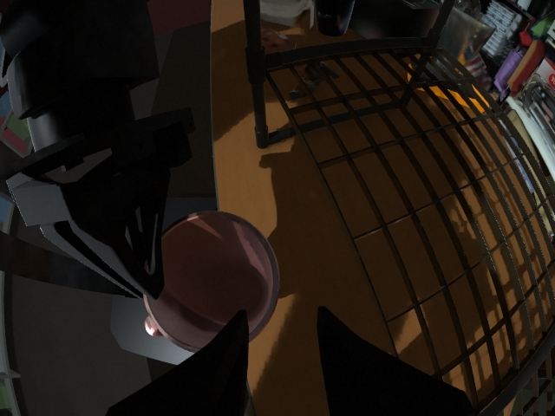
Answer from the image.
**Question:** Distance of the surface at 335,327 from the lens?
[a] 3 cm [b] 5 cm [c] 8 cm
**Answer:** c

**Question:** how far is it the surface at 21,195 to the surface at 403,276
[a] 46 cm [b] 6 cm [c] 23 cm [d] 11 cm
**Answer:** c

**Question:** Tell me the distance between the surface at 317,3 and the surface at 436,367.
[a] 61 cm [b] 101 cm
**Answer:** a

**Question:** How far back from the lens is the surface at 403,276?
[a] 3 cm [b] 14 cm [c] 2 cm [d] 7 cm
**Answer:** b

